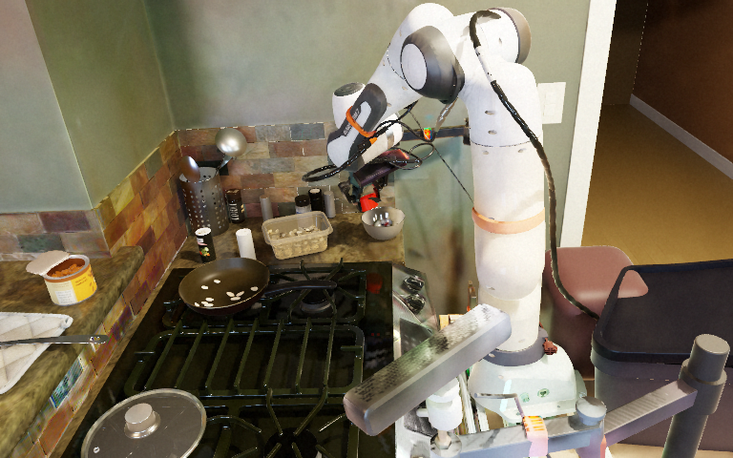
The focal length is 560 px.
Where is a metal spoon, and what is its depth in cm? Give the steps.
Pixel: (189, 170)
Edges: (183, 156), (196, 182)
Apparent size = sqrt((196 - 183)^2 + (182 - 156)^2) = 29 px
Real size ≈ 7.8 cm
Depth = focal length * real size / apparent size = 560 * 7.8 / 29 = 150.6 cm
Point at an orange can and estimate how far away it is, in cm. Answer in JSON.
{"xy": [82, 288], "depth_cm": 107.4}
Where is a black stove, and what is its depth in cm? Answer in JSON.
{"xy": [136, 373], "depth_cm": 109.7}
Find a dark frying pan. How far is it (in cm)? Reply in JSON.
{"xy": [243, 268], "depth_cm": 133.5}
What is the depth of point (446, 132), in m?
1.450
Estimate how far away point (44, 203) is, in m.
1.175
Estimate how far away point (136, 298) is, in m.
1.328
